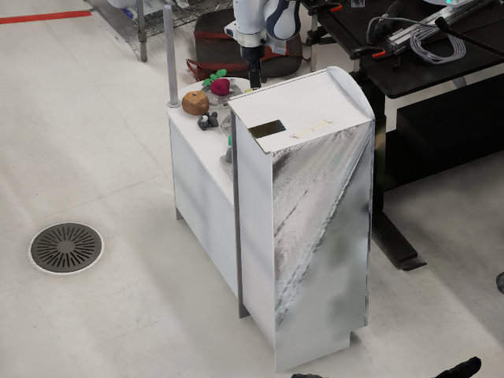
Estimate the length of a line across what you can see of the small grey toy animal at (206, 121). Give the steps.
True size ≈ 6.1 cm
Edges: (196, 123), (217, 120)
Apparent size = √((217 - 196)² + (123 - 120)²) = 21 px
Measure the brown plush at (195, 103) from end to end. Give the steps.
True size ≈ 8.2 cm
Edges: (182, 103), (209, 103)
Apparent size = 209 - 182 = 27 px
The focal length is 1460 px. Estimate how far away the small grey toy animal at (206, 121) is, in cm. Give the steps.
Depth = focal length · true size / apparent size = 1460 · 6.1 / 21 = 424.1 cm
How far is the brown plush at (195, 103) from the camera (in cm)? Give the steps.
Depth = focal length · true size / apparent size = 1460 · 8.2 / 27 = 443.4 cm
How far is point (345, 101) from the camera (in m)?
3.841
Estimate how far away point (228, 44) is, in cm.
535.6
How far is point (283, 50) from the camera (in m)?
4.255
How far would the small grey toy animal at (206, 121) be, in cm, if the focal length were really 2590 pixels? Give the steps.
Depth = focal length · true size / apparent size = 2590 · 6.1 / 21 = 752.3 cm
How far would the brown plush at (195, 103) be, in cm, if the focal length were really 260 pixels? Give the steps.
Depth = focal length · true size / apparent size = 260 · 8.2 / 27 = 79.0 cm
